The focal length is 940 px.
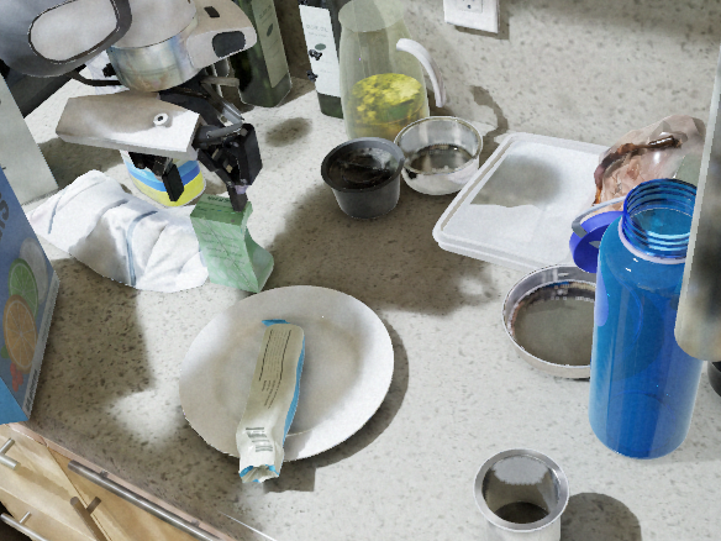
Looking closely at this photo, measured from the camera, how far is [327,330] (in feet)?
3.307

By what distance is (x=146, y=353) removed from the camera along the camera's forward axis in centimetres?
102.8

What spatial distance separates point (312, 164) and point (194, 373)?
35.3 centimetres

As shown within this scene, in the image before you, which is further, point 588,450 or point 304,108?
point 304,108

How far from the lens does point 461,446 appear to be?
0.895 m

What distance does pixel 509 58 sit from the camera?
3.677ft

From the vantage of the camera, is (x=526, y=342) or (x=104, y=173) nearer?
(x=526, y=342)

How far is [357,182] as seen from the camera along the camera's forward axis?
1.096 meters

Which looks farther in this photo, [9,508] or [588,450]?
[9,508]

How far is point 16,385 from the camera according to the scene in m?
0.961

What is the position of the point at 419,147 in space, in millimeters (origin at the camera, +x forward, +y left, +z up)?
(1186, -74, 155)

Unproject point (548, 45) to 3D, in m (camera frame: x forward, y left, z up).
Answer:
(1.078, -0.217, 0.259)

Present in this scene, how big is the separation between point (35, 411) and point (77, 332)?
0.107m

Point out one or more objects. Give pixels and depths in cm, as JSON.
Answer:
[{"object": "steel cup", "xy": [529, 526], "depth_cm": 74.2}, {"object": "pitcher", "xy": [390, 69], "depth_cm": 110.9}, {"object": "small steel bowl", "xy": [440, 140], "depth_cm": 118.6}, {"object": "small green carton", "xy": [220, 227], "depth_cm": 100.2}, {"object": "plastic wrapper", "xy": [275, 372], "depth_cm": 93.3}]

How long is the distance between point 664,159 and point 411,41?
1.093ft

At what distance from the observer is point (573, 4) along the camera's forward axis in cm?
102.3

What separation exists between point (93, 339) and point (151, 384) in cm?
10.5

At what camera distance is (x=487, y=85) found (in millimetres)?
1168
